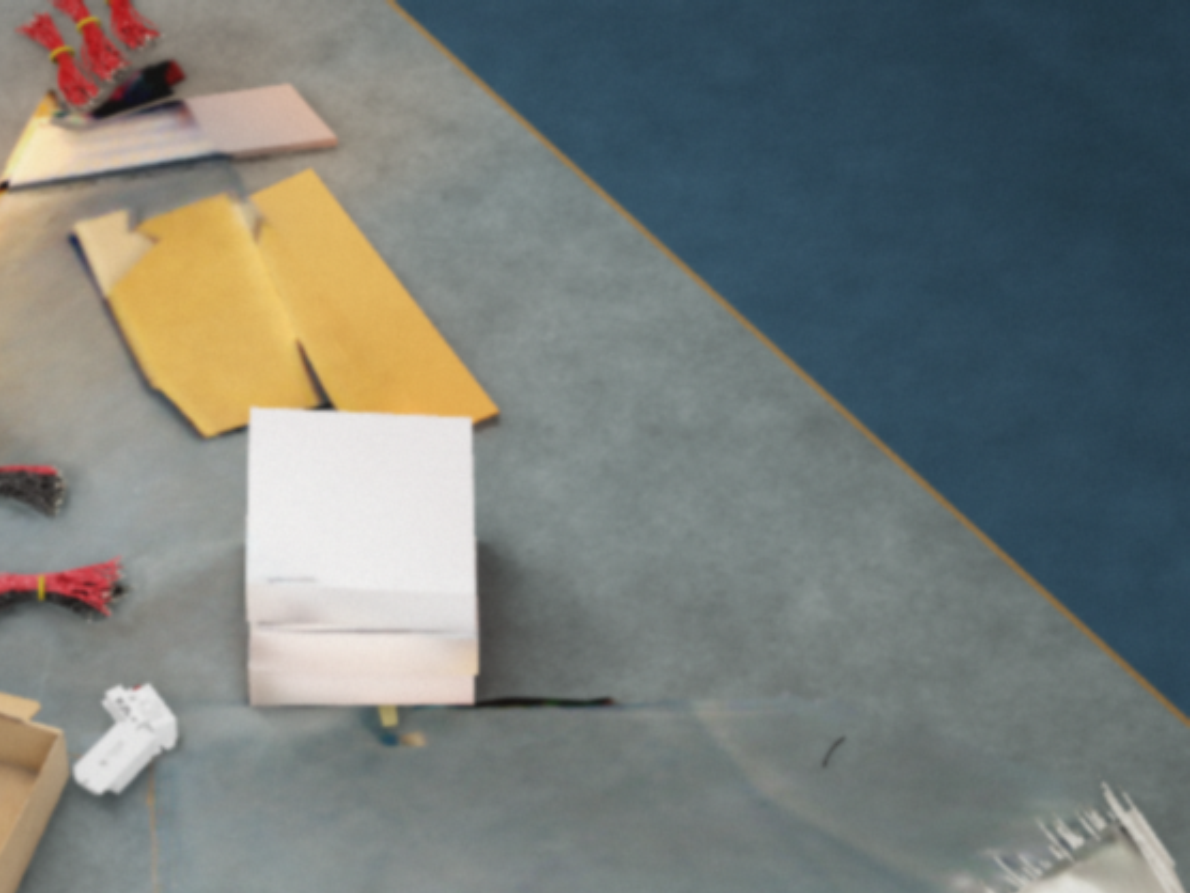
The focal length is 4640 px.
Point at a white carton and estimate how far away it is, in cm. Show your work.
Location: (451, 654)
Endpoints: (249, 635), (478, 635)
Apparent size = 478 - 249 = 229 px
True size ≈ 21.2 cm
Depth = focal length * true size / apparent size = 4640 * 21.2 / 229 = 429.6 cm
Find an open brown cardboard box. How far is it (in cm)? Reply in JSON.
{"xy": [3, 763], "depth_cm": 433.6}
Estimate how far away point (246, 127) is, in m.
4.901
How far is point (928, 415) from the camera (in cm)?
571.3
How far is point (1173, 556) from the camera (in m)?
5.564
